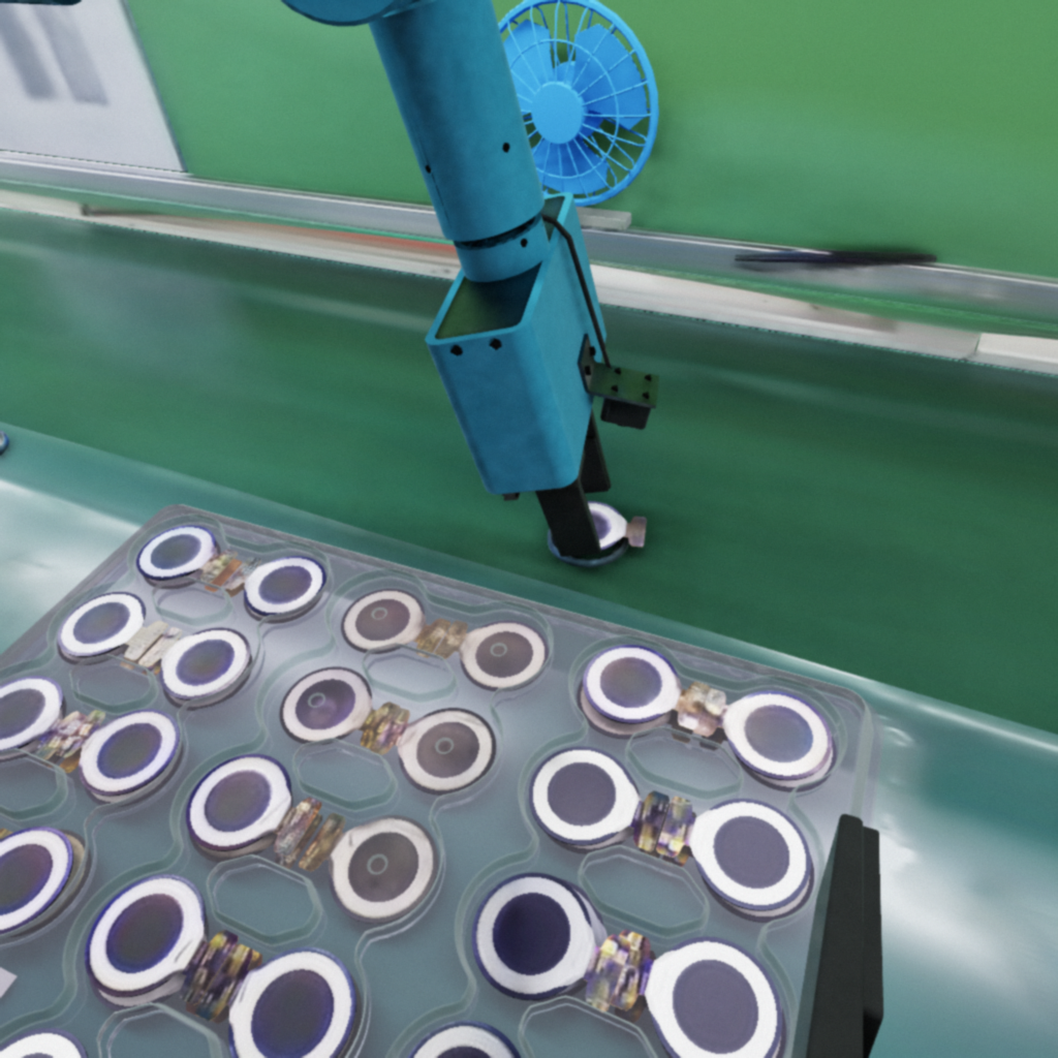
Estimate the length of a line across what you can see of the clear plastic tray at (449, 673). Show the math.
Actual size ≈ 20.2 cm
Edge pixels: (442, 576), (442, 1025)
Size in pixels = 1025 - 576 = 449 px
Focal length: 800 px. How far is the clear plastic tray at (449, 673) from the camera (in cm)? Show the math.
Distance from the camera = focal length * actual size / size in pixels = 800 * 20.2 / 449 = 36.0 cm
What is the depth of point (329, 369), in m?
0.65
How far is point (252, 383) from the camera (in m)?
0.65
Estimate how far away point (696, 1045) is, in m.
0.26
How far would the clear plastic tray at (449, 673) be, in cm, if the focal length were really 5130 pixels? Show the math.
Distance from the camera = focal length * actual size / size in pixels = 5130 * 20.2 / 449 = 230.8 cm
